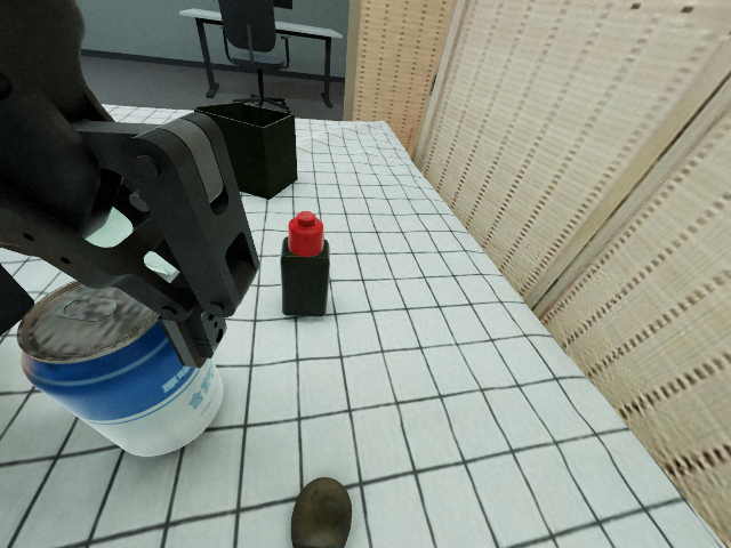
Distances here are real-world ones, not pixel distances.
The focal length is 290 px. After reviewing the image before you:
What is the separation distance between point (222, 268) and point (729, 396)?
43.5cm

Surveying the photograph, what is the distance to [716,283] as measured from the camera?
29.1 centimetres

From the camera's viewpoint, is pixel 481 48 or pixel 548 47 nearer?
pixel 548 47

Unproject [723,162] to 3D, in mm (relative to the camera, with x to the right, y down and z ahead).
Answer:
(385, -120, 307)

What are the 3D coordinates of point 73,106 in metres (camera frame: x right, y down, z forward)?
(-0.072, -0.041, 0.070)

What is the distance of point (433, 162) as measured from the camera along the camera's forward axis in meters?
0.752

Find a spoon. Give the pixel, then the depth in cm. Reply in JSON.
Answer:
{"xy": [332, 518], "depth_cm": 16.8}

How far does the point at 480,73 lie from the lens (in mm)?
579

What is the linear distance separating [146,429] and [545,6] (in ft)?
2.357

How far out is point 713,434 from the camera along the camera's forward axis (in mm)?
270

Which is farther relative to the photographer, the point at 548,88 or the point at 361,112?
the point at 361,112

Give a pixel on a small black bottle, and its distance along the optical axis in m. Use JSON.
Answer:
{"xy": [296, 283], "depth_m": 0.244}

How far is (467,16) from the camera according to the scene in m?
0.578

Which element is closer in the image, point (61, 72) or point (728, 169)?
point (61, 72)

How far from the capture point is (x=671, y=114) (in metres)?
0.357

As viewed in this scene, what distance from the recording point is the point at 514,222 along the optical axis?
58.3 centimetres

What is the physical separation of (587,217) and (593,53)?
23.7 centimetres

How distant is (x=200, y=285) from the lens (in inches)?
3.58

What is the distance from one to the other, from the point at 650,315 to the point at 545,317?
7.95 inches
